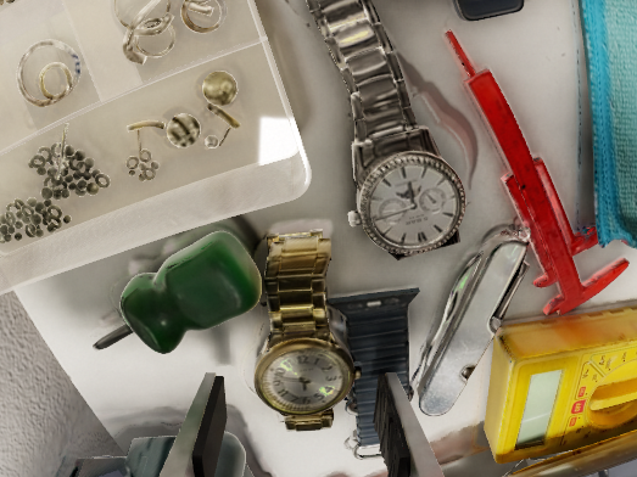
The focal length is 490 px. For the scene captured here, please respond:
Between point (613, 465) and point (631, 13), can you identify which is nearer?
point (631, 13)

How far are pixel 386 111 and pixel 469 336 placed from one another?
0.092m

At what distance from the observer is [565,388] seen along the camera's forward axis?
0.588 ft

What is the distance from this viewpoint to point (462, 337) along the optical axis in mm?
182

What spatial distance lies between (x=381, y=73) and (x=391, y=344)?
104mm

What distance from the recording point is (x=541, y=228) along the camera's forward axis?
0.171m

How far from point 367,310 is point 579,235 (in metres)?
0.090

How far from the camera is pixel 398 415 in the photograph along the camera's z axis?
14.5 cm

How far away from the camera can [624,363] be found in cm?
17.5

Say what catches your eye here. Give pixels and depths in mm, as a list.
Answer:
- gold watch (318, 363): 183 mm
- dark earrings (59, 180): 150 mm

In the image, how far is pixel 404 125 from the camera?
15.1cm

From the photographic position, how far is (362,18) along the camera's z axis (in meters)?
0.140

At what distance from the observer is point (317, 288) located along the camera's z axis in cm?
16.9

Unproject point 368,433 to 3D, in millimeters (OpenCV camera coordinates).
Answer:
(23, 87, 204)

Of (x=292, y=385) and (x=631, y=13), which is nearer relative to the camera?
(x=631, y=13)

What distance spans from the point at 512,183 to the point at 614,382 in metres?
0.109

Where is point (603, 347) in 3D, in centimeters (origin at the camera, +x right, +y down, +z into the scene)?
(11.6, 4.1, 17.1)
